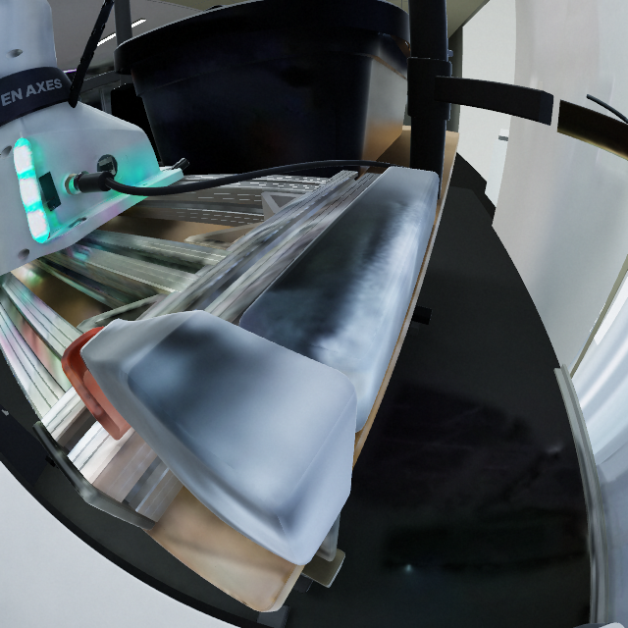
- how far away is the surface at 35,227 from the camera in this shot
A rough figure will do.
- The depth is 6 inches.
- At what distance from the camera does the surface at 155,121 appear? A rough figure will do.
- Somewhere near 13 inches.
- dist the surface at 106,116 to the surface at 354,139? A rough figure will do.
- Just about 10 inches.
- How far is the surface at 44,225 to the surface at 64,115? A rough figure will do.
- ~4 inches
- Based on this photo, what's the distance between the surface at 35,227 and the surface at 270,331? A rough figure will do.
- ~8 inches
